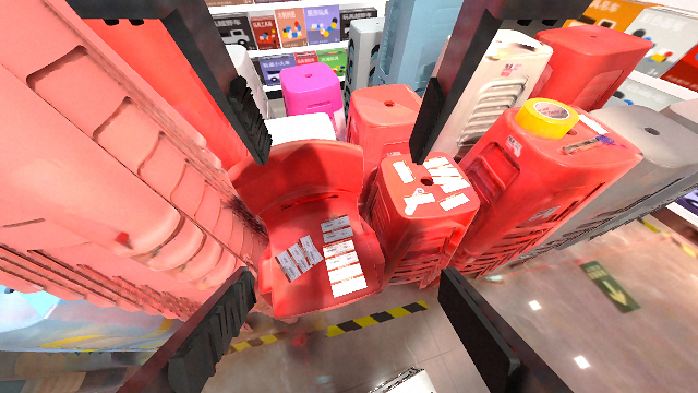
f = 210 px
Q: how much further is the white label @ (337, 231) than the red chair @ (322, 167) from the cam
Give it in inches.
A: It's 4 inches farther away.
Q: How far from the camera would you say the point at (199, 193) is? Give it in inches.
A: About 19 inches.
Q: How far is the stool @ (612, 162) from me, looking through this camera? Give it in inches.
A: 21 inches from the camera.
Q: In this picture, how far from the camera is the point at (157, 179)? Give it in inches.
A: Estimated at 15 inches.
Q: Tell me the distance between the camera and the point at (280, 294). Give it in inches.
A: About 22 inches.
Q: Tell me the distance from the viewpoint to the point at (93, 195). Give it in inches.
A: 11 inches.
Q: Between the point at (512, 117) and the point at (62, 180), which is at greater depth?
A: The point at (512, 117) is the farther one.
